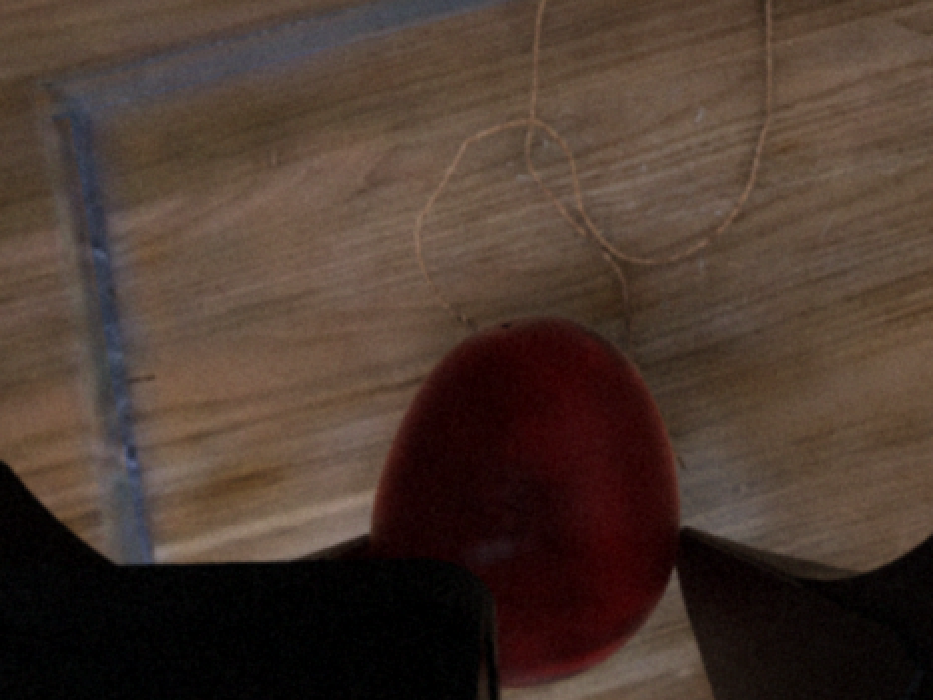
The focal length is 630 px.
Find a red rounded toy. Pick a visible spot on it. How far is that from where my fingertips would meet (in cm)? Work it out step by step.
Where the fingertips would meet: pixel (525, 546), depth ≈ 15.6 cm
Red rounded toy: pixel (563, 495), depth ≈ 12.8 cm
Forward = object depth - fingertip depth = 12.8 - 15.6 = -2.8 cm
Right of the fingertips ≈ 0.8 cm
Down from the fingertips ≈ -2.1 cm
Total distance = √(forward² + right² + down²) = √((-2.8)² + 0.8² + (-2.1)²) = 3.6 cm
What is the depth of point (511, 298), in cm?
31.6
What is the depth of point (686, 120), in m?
0.335
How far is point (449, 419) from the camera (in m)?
0.136
